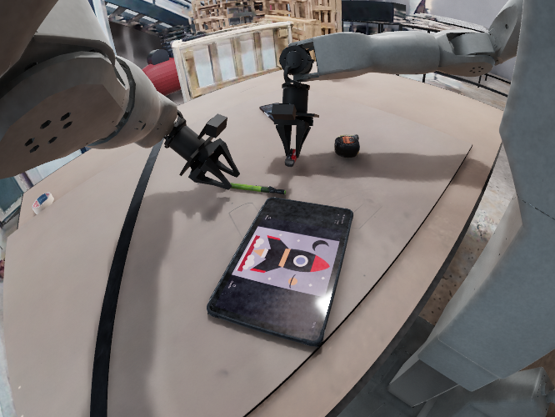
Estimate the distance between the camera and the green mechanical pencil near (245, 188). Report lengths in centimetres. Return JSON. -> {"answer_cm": 56.6}
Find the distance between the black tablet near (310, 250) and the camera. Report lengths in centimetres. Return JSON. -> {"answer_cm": 41.7}
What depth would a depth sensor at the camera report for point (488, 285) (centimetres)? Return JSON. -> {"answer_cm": 24.1}
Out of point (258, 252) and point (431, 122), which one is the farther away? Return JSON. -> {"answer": "point (431, 122)"}
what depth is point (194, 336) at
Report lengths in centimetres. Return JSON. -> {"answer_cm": 33.6}
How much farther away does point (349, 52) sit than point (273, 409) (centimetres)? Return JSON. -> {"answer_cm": 22.2}
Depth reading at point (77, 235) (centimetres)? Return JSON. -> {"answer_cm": 52.3}
